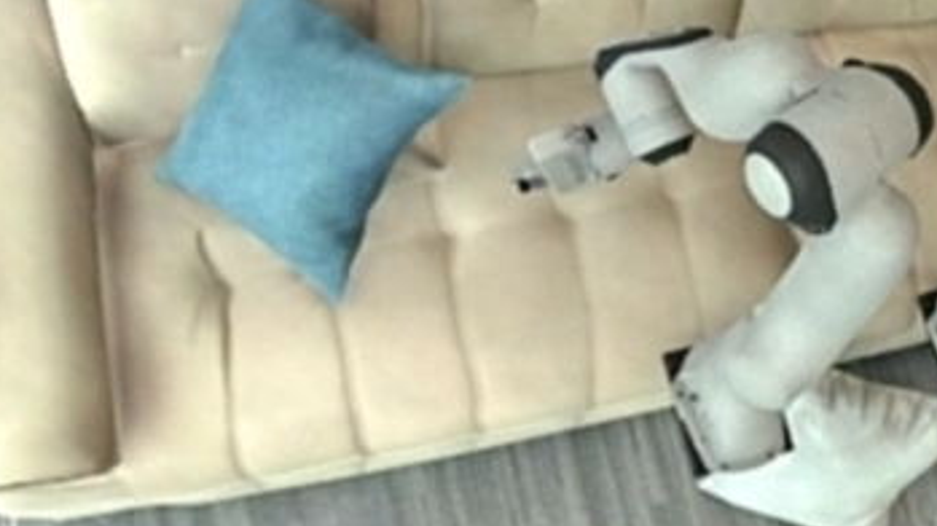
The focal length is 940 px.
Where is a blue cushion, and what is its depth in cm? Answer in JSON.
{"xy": [342, 114], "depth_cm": 126.7}
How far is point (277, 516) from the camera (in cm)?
176.4
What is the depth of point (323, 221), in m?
1.348
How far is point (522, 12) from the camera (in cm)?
155.8
